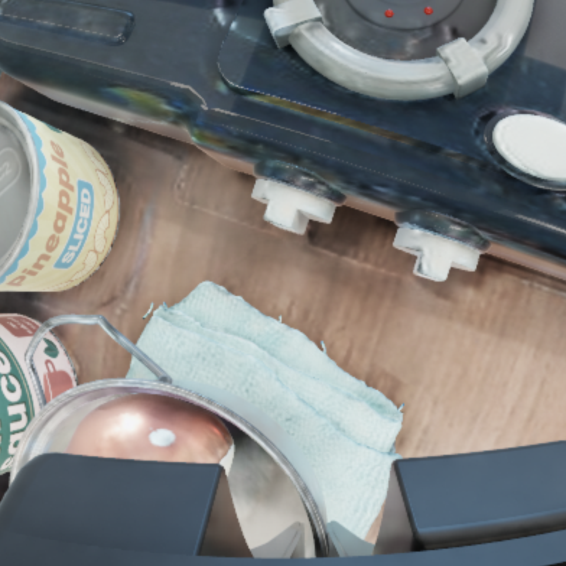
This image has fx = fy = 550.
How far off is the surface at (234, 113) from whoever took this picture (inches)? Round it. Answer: 6 inches.
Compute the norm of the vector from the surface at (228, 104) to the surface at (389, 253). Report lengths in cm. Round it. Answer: 8 centimeters.
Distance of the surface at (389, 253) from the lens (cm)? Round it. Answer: 19 centimeters.
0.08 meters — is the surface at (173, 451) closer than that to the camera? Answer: No.
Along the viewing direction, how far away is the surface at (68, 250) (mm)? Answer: 187 millimeters.
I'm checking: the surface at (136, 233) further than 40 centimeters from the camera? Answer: No.
